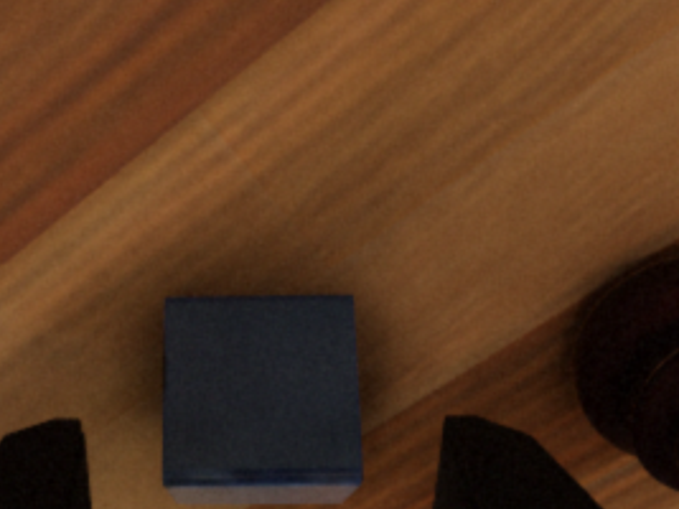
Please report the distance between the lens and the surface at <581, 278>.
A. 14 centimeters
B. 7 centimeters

A

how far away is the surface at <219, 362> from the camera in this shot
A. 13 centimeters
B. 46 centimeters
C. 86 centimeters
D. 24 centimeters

A

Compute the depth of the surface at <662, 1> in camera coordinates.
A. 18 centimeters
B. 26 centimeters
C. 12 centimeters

C

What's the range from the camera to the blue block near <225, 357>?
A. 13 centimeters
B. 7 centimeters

A

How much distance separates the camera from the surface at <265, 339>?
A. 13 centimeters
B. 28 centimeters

A

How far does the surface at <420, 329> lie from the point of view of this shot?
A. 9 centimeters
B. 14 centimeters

B

